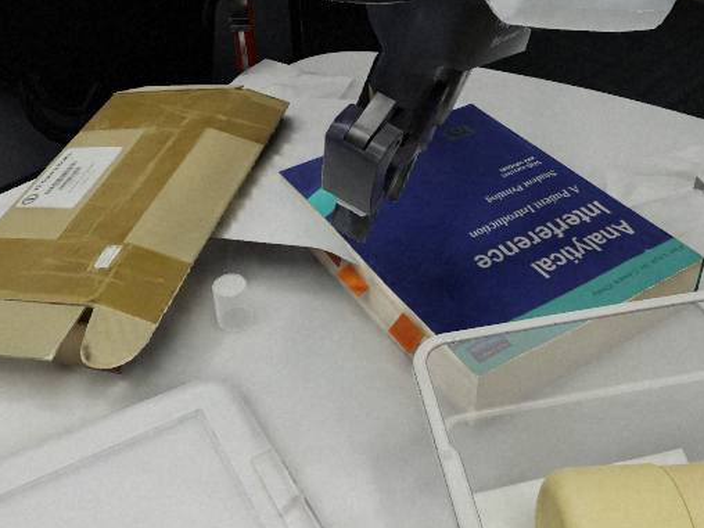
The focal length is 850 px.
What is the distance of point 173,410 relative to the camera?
509mm

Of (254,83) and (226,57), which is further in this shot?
(226,57)

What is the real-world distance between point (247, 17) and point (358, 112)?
46.5 centimetres

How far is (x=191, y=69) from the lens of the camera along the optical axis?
1572 millimetres

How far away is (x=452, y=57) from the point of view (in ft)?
1.139

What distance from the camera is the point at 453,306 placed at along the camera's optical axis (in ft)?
1.706

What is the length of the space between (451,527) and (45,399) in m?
0.263

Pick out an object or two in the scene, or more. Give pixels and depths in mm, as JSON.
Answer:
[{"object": "brown cardboard box", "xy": [118, 203], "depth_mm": 584}]

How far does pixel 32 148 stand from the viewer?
1795 mm

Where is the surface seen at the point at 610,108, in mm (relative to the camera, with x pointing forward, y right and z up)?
(759, 231, 139)

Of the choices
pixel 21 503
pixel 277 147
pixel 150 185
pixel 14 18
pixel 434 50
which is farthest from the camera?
pixel 14 18

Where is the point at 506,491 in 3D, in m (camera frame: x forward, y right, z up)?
(0.458, 0.083, -0.122)

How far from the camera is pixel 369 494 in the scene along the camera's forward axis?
47.4cm

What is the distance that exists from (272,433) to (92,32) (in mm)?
1167

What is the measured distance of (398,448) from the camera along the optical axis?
1.627 ft

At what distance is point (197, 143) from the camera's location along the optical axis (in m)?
0.629

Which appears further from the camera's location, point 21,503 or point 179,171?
point 179,171

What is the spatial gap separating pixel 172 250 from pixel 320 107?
23.7 cm
